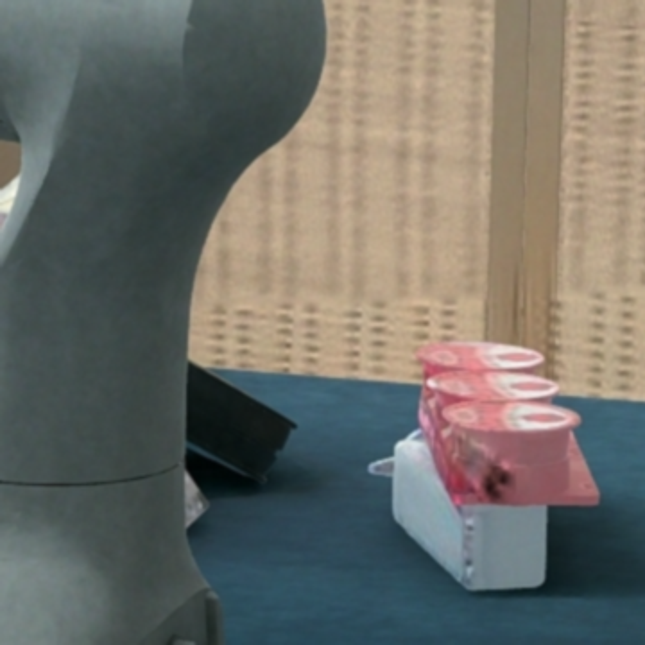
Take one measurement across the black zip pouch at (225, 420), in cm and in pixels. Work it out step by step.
True size ≈ 4.3 cm
Opposite edges: (206, 456), (243, 391)
Size in the image = √((243 − 206)² + (456 − 391)²) = 75 px
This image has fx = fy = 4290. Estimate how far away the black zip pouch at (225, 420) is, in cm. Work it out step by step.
Depth = focal length × true size / size in the image = 4290 × 4.3 / 75 = 246.0 cm
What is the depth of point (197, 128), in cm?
176.4
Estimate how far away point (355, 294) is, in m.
3.478
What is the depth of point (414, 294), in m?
3.456
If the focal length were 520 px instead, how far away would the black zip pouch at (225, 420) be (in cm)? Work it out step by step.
Depth = focal length × true size / size in the image = 520 × 4.3 / 75 = 29.8 cm
